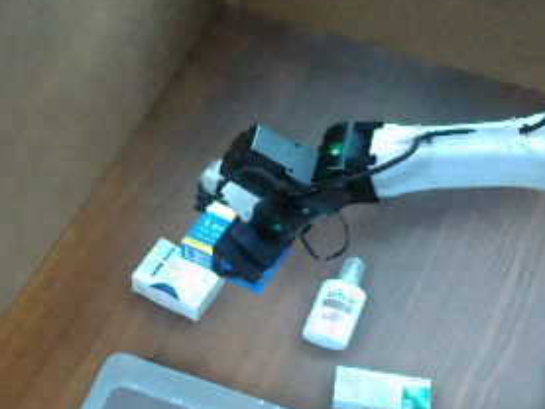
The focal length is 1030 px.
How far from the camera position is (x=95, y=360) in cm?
137.8

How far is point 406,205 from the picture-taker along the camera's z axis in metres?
1.579

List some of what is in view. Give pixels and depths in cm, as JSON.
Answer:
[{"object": "white box", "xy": [191, 288], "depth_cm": 141.4}, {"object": "white small bottle", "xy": [325, 315], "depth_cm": 140.8}]

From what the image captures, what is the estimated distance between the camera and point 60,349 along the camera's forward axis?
1387 mm

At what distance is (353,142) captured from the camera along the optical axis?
1.096 meters

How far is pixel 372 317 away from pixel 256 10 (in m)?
0.662

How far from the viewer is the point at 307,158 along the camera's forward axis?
3.725ft

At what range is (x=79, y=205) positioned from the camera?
1542mm

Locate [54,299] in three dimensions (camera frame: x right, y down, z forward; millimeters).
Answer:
(-309, 135, 1438)

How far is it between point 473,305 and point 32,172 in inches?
24.89

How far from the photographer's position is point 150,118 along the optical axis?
65.90 inches

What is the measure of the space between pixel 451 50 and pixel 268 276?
0.651 meters

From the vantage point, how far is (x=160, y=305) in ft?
4.727

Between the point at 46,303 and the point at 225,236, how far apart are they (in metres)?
0.353

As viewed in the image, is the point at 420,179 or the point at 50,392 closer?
the point at 420,179

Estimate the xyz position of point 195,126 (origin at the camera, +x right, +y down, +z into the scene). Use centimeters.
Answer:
(-12.4, -12.5, 166.6)
